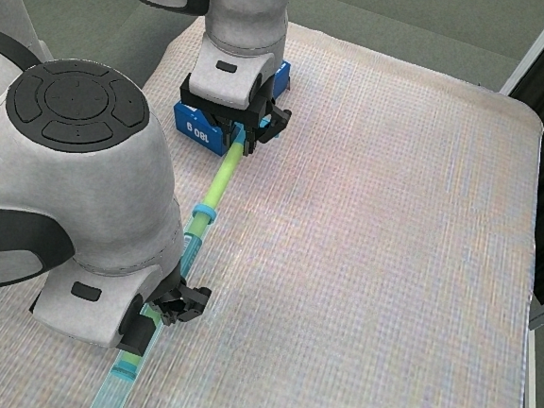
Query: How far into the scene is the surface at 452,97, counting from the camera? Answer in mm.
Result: 935
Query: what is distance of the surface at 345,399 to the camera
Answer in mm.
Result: 626
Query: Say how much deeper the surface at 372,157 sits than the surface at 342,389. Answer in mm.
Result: 207
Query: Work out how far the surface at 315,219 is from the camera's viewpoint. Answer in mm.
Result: 764
